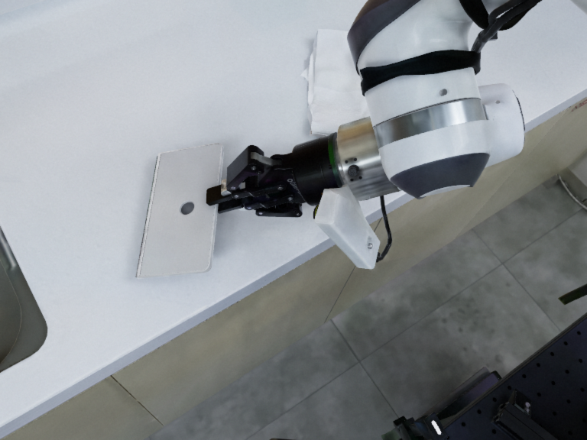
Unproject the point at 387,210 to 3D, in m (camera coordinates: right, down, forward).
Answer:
(0.141, -0.014, 0.780)

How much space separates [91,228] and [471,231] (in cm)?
136.5

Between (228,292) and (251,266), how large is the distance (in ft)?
0.150

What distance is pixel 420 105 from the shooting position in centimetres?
41.9

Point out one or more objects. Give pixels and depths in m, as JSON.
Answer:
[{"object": "drip tray", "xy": [174, 236], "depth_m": 0.632}]

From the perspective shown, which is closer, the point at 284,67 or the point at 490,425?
the point at 490,425

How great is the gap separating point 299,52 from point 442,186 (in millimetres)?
514

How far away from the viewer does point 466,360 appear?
1535mm

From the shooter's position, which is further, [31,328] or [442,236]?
[442,236]

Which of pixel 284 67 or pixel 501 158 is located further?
pixel 284 67

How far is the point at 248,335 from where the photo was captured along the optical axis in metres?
0.972

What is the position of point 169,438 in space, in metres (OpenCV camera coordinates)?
(-0.325, 0.572, 1.356)

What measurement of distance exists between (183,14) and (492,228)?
128.2 cm

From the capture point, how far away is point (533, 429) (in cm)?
67.7

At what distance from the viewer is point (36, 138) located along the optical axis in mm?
741

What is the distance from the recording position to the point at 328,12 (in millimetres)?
923

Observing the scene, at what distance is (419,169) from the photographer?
42.7 centimetres

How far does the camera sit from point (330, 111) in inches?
31.43
